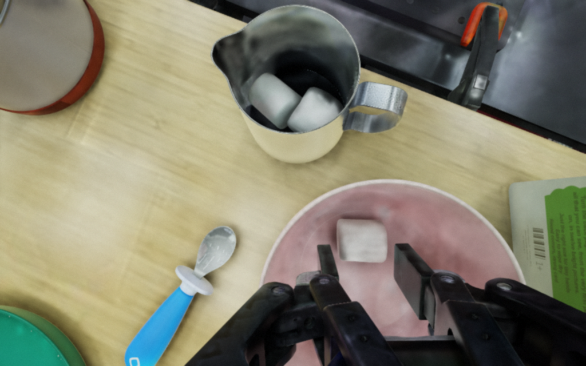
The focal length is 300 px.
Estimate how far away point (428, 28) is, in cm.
27.8
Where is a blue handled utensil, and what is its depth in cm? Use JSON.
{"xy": [225, 246], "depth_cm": 23.1}
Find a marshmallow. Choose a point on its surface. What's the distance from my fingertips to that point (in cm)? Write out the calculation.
Where the fingertips would meet: at (362, 259), depth ≈ 16.7 cm
Marshmallow: at (361, 243), depth ≈ 19.3 cm
Ahead = object depth - fingertip depth = 19.3 - 16.7 = 2.6 cm
Right of the fingertips ≈ 0.6 cm
Down from the fingertips ≈ -0.3 cm
Total distance = √(ahead² + right² + down²) = √(2.6² + 0.6² + (-0.3)²) = 2.7 cm
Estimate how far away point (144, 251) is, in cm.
23.9
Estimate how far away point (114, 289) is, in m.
0.238
